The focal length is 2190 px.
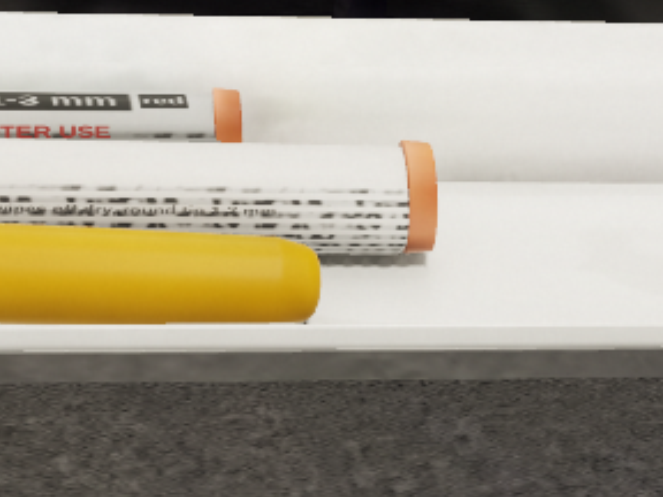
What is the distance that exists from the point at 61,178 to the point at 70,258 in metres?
0.022

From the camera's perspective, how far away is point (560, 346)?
32.7cm

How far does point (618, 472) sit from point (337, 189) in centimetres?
158.7

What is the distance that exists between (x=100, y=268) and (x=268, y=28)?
0.084 metres

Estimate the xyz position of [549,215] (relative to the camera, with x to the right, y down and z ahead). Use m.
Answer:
(0.037, -0.006, 0.374)

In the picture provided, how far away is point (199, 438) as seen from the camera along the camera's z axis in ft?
6.185

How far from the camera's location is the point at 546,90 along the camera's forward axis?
1.275ft

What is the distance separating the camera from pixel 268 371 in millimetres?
2010

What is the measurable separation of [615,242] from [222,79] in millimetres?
72

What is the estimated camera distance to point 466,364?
6.750ft

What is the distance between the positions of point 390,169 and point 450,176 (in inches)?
1.96

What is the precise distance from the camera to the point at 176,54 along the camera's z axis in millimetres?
375

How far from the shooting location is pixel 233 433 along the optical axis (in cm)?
189.8

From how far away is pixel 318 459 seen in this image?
1.871 metres

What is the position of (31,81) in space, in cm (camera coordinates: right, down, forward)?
(-5.1, -2.8, 36.9)

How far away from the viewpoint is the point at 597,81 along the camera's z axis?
0.390m

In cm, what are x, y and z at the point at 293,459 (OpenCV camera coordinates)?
(-3.2, 17.9, 186.7)
